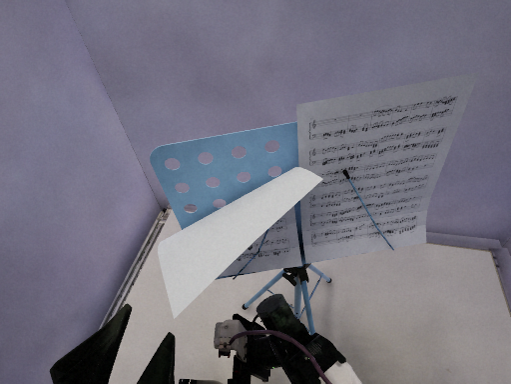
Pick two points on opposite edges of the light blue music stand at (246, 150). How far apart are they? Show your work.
Real size ≈ 19.7 cm
Edge pixels: (163, 191), (297, 127)
Apparent size = √((297 − 163)² + (191 − 127)²) = 148 px
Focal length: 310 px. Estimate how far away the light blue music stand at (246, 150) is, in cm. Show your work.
Depth = focal length × real size / apparent size = 310 × 19.7 / 148 = 41.3 cm
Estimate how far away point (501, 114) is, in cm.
72.9
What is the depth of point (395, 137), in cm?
40.8
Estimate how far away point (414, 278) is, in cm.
95.7
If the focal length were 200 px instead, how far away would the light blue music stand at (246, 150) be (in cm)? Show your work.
Depth = focal length × real size / apparent size = 200 × 19.7 / 148 = 26.6 cm
